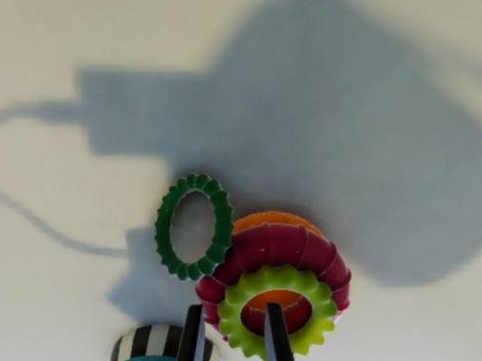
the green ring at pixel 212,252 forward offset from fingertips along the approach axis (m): 0.022
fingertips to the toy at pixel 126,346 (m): 0.142
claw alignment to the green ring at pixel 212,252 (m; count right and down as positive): (-0.012, -0.020)
